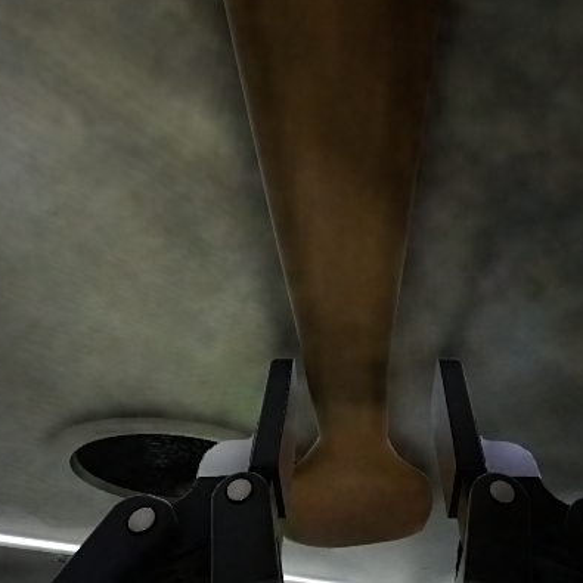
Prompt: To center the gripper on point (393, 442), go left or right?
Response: right

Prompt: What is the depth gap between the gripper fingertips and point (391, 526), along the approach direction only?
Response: around 2.8 centimetres

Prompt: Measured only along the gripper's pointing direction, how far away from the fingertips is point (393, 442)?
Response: around 2.0 centimetres

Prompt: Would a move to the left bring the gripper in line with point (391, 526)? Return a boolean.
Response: false

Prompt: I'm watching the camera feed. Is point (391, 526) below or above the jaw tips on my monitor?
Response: below

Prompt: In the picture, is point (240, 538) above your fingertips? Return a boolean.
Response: false

